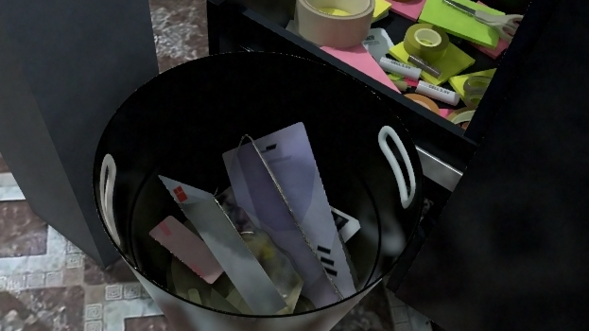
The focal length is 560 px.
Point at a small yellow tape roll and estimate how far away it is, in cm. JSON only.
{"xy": [437, 39], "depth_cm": 68.5}
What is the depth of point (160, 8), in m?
1.026
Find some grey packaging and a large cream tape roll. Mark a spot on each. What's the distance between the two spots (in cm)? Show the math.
Grey packaging: pixel (201, 202), depth ≈ 56.3 cm
Large cream tape roll: pixel (360, 18), depth ≈ 62.5 cm
Offset across the image ≈ 26.7 cm
Depth offset = 62.5 − 56.3 = 6.2 cm
Straight-line distance = √(offset across the image² + depth offset²) = √(26.7² + 6.2²) = 27.4 cm
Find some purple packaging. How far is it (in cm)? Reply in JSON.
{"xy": [281, 191], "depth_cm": 56.9}
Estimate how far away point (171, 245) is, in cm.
56.8
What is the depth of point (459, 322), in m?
0.653
